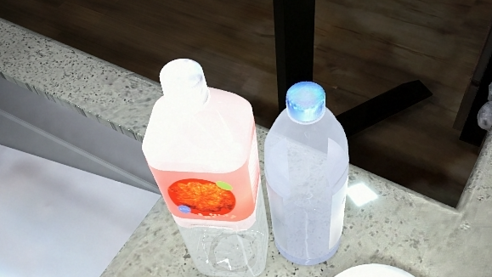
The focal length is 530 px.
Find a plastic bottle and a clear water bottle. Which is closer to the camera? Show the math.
Plastic bottle: at (221, 183), depth ~ 44.0 cm
Clear water bottle: at (306, 234), depth ~ 55.1 cm
Depths: 44.0 < 55.1
Closer to the camera: plastic bottle
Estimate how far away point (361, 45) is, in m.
2.004
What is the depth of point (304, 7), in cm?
117.7
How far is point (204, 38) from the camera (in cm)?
209.6
